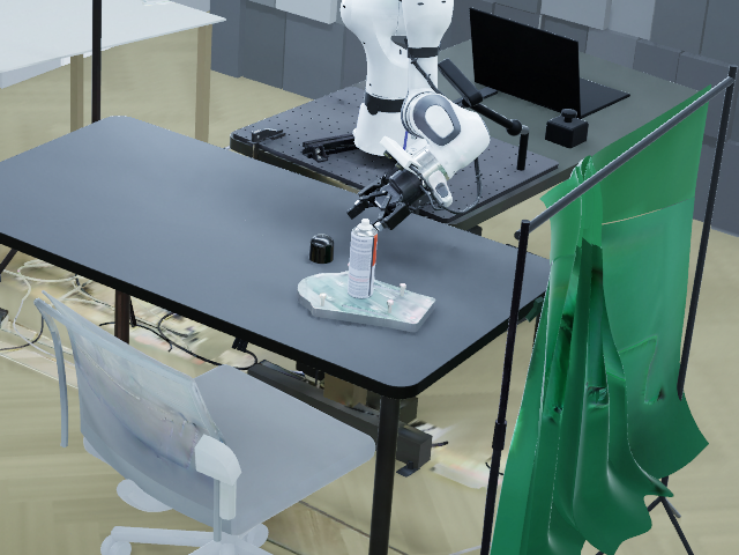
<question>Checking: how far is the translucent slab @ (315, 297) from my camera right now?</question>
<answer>3.82 meters</answer>
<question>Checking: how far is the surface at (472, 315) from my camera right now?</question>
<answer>3.85 meters</answer>
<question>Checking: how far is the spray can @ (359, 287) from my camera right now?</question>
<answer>3.81 meters</answer>
